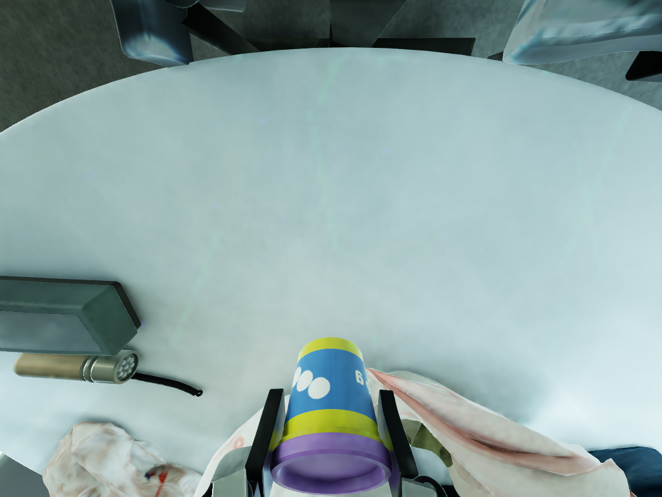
The camera is separated from the surface at (549, 90) by 109 mm.
The camera is separated from the grey rectangular block at (106, 331) by 164 mm.
The camera is separated from the blue yellow container at (337, 374) by 111 mm.
The camera is separated from the surface at (368, 437) by 90 mm.
The camera is separated from the surface at (17, 49) by 689 mm.
The camera is separated from the surface at (167, 154) by 128 mm.
Of the surface at (419, 468) and the surface at (454, 268), the one with the larger depth is the surface at (454, 268).
